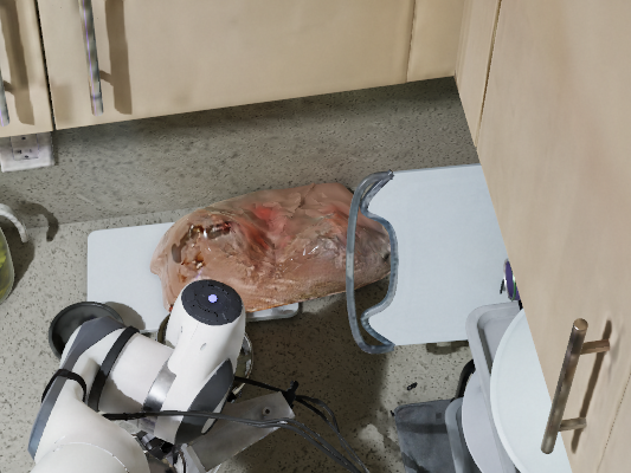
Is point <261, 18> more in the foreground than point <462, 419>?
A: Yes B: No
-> A
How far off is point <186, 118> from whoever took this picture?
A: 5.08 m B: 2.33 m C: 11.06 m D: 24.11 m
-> B
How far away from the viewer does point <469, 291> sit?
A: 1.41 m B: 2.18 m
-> B
